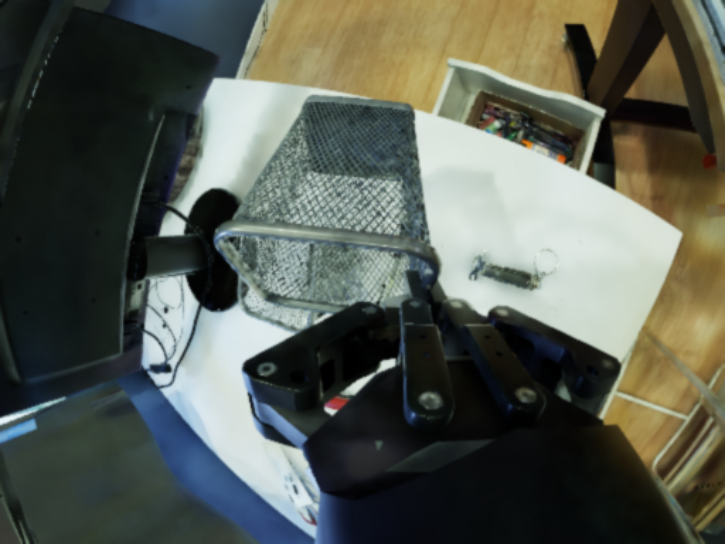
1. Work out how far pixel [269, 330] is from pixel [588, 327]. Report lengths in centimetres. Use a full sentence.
The Euclidean distance from pixel [269, 330] to pixel [588, 327] measures 40.9 centimetres.
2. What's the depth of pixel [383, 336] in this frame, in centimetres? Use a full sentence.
Along the camera's viewing axis, pixel [383, 336] is 11.6 centimetres out.
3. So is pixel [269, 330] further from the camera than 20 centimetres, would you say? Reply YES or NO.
YES
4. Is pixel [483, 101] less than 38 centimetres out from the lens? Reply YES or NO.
NO
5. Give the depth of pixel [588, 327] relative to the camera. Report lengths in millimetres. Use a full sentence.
The distance from the camera to pixel [588, 327] is 256 millimetres.
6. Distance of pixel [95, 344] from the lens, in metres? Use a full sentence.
Relative to the camera, pixel [95, 344] sits at a depth of 0.340 metres.
